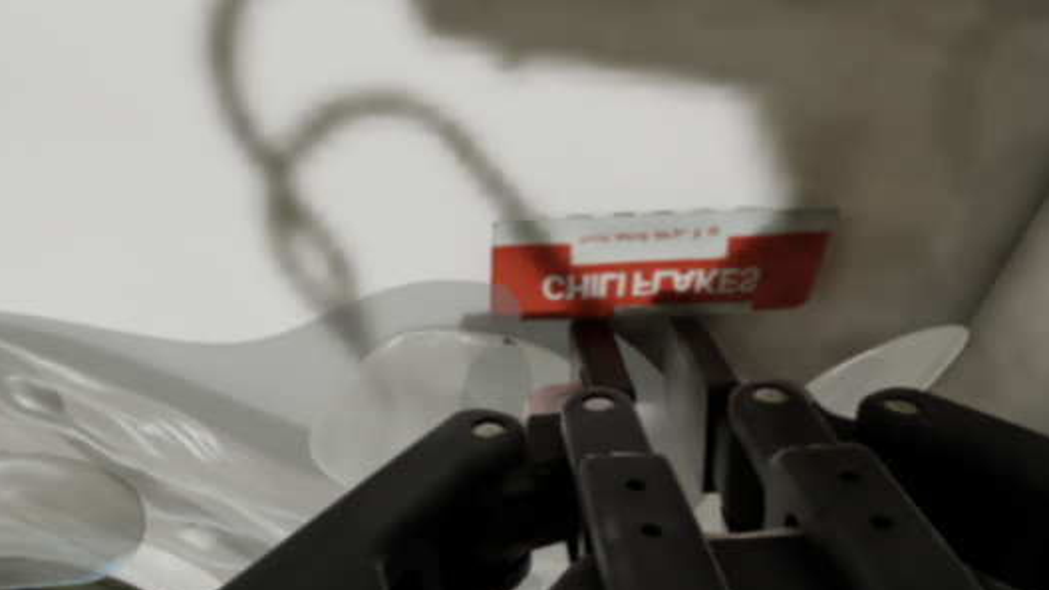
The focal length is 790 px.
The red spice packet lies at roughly 156 mm from the camera.
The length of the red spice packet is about 65 mm.
